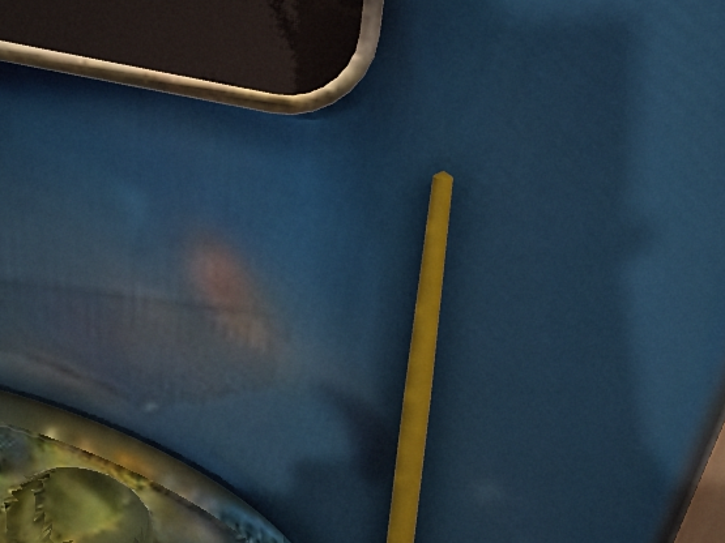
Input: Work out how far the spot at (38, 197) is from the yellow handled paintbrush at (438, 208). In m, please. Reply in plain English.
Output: The real-world distance between the spot at (38, 197) and the yellow handled paintbrush at (438, 208) is approximately 0.066 meters.
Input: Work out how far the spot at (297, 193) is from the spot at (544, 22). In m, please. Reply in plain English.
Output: The real-world distance between the spot at (297, 193) and the spot at (544, 22) is approximately 0.046 meters.
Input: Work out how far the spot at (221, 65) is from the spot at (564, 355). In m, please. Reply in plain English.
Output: The real-world distance between the spot at (221, 65) and the spot at (564, 355) is approximately 0.078 meters.
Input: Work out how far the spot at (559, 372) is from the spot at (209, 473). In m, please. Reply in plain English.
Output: The real-world distance between the spot at (559, 372) and the spot at (209, 473) is approximately 0.071 meters.
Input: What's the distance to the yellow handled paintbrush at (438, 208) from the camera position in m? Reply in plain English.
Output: The z-distance from the camera to the yellow handled paintbrush at (438, 208) is 0.111 meters.
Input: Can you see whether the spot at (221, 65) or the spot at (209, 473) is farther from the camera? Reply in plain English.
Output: Checking the spot at (221, 65) against the spot at (209, 473), the farther from the camera turns out to be the spot at (209, 473).
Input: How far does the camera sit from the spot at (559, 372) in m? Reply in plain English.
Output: The distance from the camera to the spot at (559, 372) is 0.128 meters.
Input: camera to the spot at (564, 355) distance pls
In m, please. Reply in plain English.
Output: The spot at (564, 355) sits 0.126 meters from the camera.
